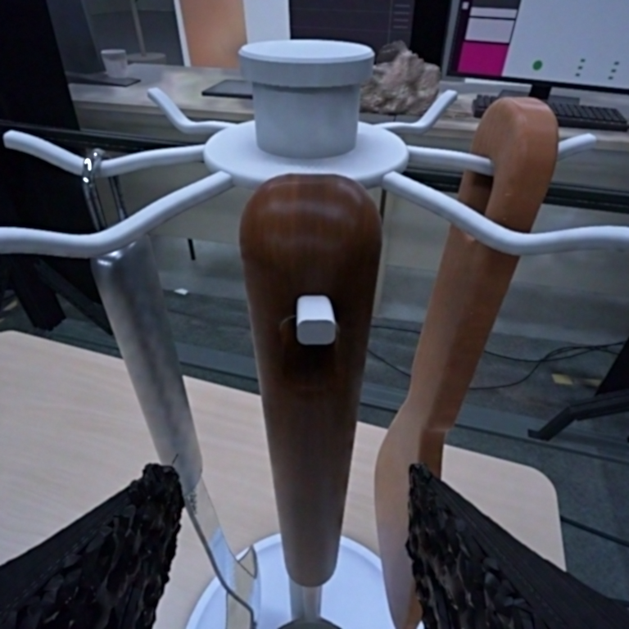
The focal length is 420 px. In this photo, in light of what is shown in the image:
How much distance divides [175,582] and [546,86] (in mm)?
1570

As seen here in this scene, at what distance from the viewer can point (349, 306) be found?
5.0 cm

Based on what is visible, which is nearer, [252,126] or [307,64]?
[307,64]

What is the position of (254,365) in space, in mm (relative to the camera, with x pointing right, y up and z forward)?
(-201, -171, 1413)

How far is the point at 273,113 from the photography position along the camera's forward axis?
7.5 cm

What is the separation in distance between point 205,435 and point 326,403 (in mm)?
493

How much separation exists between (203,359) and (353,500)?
41.77 inches

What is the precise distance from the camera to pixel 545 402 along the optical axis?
133.0cm

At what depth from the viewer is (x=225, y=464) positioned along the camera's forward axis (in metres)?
0.488

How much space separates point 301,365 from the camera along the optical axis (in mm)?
64

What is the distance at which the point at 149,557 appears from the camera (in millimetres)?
80

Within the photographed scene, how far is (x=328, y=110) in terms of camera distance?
0.074 m

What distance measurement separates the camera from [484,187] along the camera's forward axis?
0.100 m

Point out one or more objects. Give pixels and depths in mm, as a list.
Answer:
- metal utensil [134,329]: 104 mm
- white utensil rack stand [323,73]: 68 mm
- ladle [306,381]: 62 mm

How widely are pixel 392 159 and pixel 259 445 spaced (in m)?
0.473

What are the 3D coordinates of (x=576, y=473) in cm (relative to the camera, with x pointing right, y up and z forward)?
(70.9, -43.0, 114.4)

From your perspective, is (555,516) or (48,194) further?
(48,194)

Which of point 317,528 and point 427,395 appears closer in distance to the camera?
point 317,528
